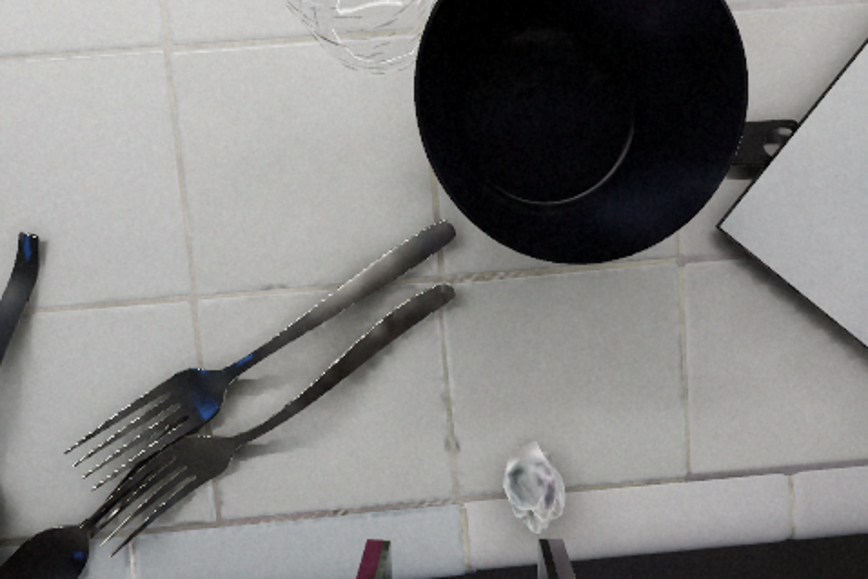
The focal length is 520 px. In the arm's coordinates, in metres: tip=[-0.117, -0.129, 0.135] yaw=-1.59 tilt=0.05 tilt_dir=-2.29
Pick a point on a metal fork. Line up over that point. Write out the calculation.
Metal fork: at (204, 387)
Spot straight below the gripper: (455, 424)
Gap right in the image ≈ -0.110 m
Gap up in the image ≈ 0.023 m
Image right, in the arm's axes = (cos(yaw), sin(yaw)) = (cos(-1.59), sin(-1.59)) = (-0.019, -1.000)
Image up, in the arm's axes = (-sin(yaw), cos(yaw)) = (1.000, -0.019)
Move = gap right · image right + gap up · image up = -0.110 · (-0.019, -1.000) + 0.023 · (1.000, -0.019) = (0.025, 0.110) m
Goal = tip + move = (-0.117, -0.129) + (0.025, 0.110) = (-0.092, -0.019) m
Distance to move = √(0.025² + 0.110²) = 0.113 m
Lined up already (within 0.02 m)? 0.113 ≥ 0.02, so no
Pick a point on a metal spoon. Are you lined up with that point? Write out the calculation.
Metal spoon: at (57, 554)
Spot straight below the gripper: (455, 424)
Gap right in the image ≈ -0.182 m
Gap up in the image ≈ -0.057 m
Image right, in the arm's axes = (cos(yaw), sin(yaw)) = (cos(-1.59), sin(-1.59)) = (-0.019, -1.000)
Image up, in the arm's axes = (-sin(yaw), cos(yaw)) = (1.000, -0.019)
Move = gap right · image right + gap up · image up = -0.182 · (-0.019, -1.000) + (-0.057) · (1.000, -0.019) = (-0.054, 0.183) m
Goal = tip + move = (-0.117, -0.129) + (-0.054, 0.183) = (-0.171, 0.054) m
Distance to move = √((-0.054)² + 0.183²) = 0.191 m
Lined up (within 0.02 m)? 0.191 ≥ 0.02, so no
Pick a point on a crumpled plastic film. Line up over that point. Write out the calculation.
Crumpled plastic film: at (532, 467)
Spot straight below the gripper: (455, 424)
Gap right in the image ≈ 0.031 m
Gap up in the image ≈ -0.004 m
Image right, in the arm's axes = (cos(yaw), sin(yaw)) = (cos(-1.59), sin(-1.59)) = (-0.019, -1.000)
Image up, in the arm's axes = (-sin(yaw), cos(yaw)) = (1.000, -0.019)
Move = gap right · image right + gap up · image up = 0.031 · (-0.019, -1.000) + (-0.004) · (1.000, -0.019) = (-0.005, -0.031) m
Goal = tip + move = (-0.117, -0.129) + (-0.005, -0.031) = (-0.122, -0.160) m
Distance to move = √((-0.005)² + (-0.031)²) = 0.031 m
Lined up already (within 0.02 m)? 0.031 ≥ 0.02, so no
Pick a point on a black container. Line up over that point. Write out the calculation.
Black container: at (636, 89)
Spot straight below the gripper: (455, 424)
Gap right in the image ≈ 0.063 m
Gap up in the image ≈ 0.145 m
Image right, in the arm's axes = (cos(yaw), sin(yaw)) = (cos(-1.59), sin(-1.59)) = (-0.019, -1.000)
Image up, in the arm's axes = (-sin(yaw), cos(yaw)) = (1.000, -0.019)
Move = gap right · image right + gap up · image up = 0.063 · (-0.019, -1.000) + 0.145 · (1.000, -0.019) = (0.144, -0.066) m
Goal = tip + move = (-0.117, -0.129) + (0.144, -0.066) = (0.027, -0.195) m
Distance to move = √(0.144² + (-0.066)²) = 0.158 m
Lined up already (within 0.02 m)? 0.158 ≥ 0.02, so no
